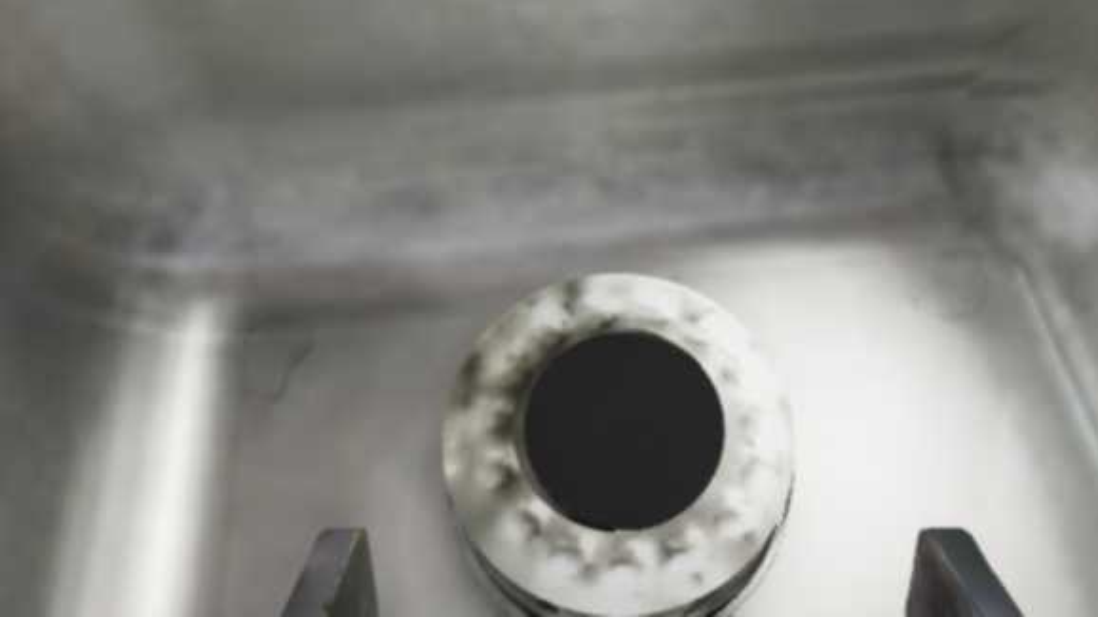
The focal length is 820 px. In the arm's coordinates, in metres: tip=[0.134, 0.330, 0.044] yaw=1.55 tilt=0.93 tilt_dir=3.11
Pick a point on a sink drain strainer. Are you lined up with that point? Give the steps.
Sink drain strainer: pixel (578, 492)
Where the gripper would land, going straight down: (633, 544)
Offset right in the picture ≈ -0.011 m
Offset up in the picture ≈ 0.009 m
Picture right, in the arm's axes = (cos(yaw), sin(yaw)) = (cos(1.55), sin(1.55)) = (0.021, 1.000)
Picture up, in the arm's axes = (-sin(yaw), cos(yaw)) = (-1.000, 0.021)
Move = offset right · picture right + offset up · picture up = -0.011 · (0.021, 1.000) + 0.009 · (-1.000, 0.021) = (-0.009, -0.011) m
Goal = tip + move = (0.134, 0.330) + (-0.009, -0.011) = (0.125, 0.319) m
Length of the move = √((-0.009)² + (-0.011)²) = 0.014 m
Lined up (within 0.02 m)? 0.014 < 0.02, so yes
